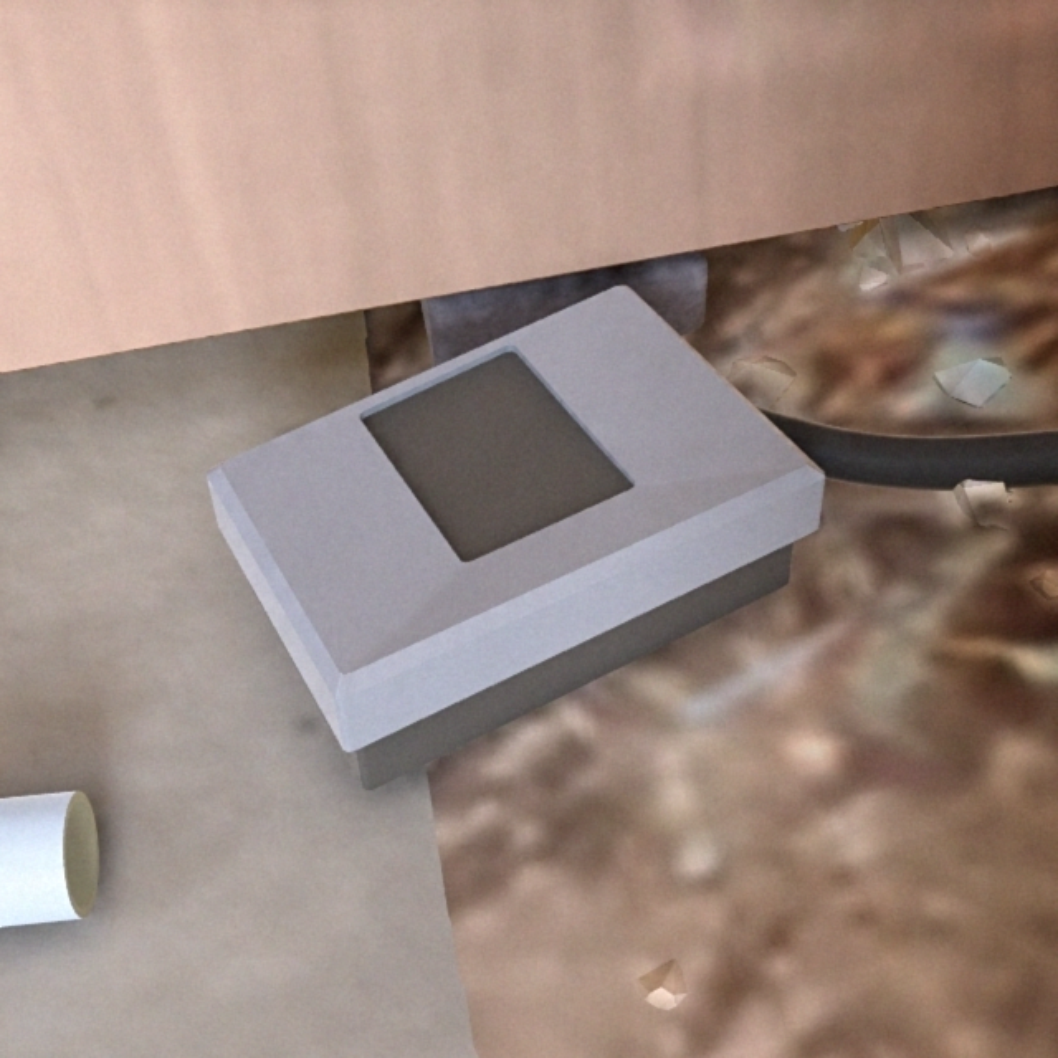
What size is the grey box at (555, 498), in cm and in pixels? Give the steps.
Real span ≈ 12.5 cm
Endpoints: (278, 636), (750, 402)
Span in the image = √((750 − 278)² + (636 − 402)²) = 527 px
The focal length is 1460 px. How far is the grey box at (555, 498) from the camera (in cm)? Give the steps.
Distance = focal length × real span / span in the image = 1460 × 12.5 / 527 = 34.6 cm
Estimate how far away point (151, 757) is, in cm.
34.8
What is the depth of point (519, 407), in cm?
35.8
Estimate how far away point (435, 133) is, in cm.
37.0
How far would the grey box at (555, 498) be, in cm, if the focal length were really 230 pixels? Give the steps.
Distance = focal length × real span / span in the image = 230 × 12.5 / 527 = 5.5 cm
